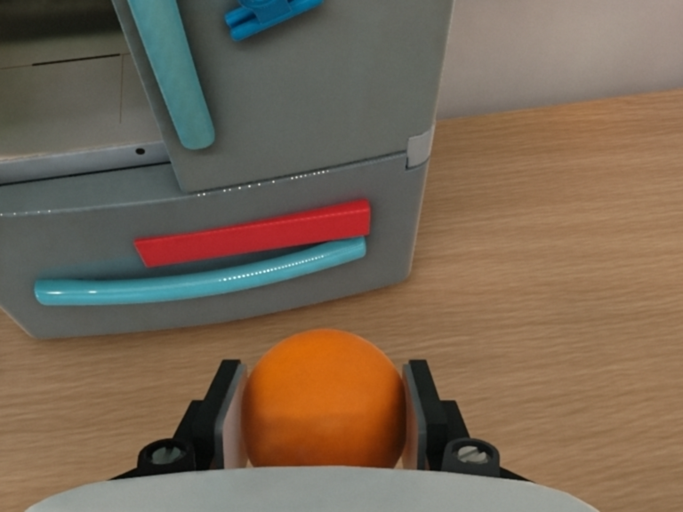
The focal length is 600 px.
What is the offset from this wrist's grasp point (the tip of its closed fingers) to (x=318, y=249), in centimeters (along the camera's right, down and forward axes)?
(-1.3, -5.1, 30.4)

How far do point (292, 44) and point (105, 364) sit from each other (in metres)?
0.37

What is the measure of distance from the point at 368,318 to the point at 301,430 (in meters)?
0.43

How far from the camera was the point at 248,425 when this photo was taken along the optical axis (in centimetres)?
16.1

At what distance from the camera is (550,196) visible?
2.181ft

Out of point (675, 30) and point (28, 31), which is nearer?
point (28, 31)

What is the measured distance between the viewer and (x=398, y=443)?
0.16m

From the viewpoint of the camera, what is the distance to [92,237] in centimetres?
43.2

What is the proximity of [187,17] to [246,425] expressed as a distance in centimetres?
22.3

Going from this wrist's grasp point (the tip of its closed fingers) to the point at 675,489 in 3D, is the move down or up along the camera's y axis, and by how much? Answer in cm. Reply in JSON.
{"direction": "down", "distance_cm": 14.8}

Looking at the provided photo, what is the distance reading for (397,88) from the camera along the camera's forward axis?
0.38m

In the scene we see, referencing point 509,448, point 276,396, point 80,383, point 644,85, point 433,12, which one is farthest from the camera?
point 644,85

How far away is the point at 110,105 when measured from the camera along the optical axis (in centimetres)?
43.6

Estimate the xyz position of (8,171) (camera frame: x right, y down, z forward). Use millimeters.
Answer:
(-231, -59, 414)

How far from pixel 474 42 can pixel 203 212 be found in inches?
15.99

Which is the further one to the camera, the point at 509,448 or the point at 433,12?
the point at 509,448

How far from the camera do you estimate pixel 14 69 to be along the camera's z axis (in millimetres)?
458

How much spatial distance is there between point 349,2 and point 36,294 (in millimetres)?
331

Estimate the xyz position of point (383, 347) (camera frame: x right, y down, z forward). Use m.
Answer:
(0.040, 0.087, 0.568)

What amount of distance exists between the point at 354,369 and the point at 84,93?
0.38m

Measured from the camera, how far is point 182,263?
18.67 inches

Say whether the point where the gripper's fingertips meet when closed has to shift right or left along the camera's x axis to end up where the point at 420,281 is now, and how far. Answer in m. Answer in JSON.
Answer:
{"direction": "right", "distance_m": 0.085}

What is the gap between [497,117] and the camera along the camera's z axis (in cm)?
73.1

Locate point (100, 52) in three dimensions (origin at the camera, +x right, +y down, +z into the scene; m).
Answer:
(-0.189, -0.159, 0.468)

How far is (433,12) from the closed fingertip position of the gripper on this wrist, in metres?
0.25

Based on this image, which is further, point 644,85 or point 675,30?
point 644,85

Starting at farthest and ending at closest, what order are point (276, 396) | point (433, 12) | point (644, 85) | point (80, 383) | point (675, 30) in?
1. point (644, 85)
2. point (675, 30)
3. point (80, 383)
4. point (433, 12)
5. point (276, 396)
